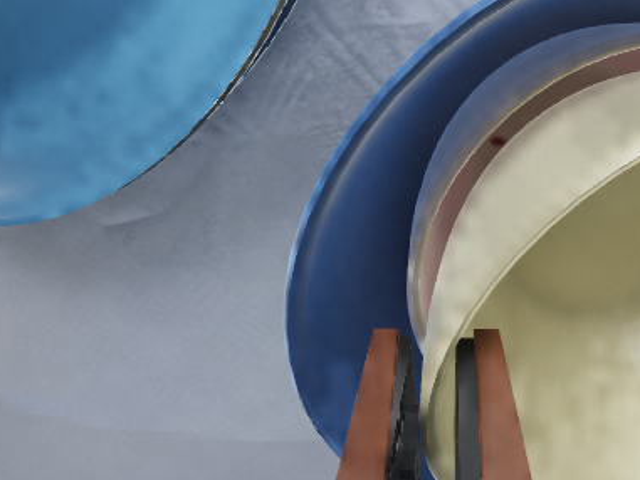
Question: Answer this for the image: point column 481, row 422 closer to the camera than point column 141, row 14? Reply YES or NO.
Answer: YES

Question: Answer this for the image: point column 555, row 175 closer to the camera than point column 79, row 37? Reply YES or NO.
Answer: YES

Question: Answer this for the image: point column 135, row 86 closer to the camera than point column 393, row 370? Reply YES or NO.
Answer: NO

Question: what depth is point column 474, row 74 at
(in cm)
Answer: 14.4 centimeters, roughly.

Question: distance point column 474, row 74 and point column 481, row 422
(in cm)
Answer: Best guess: 10.3 centimeters.

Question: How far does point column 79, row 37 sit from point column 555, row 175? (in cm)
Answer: ~13.5 centimeters

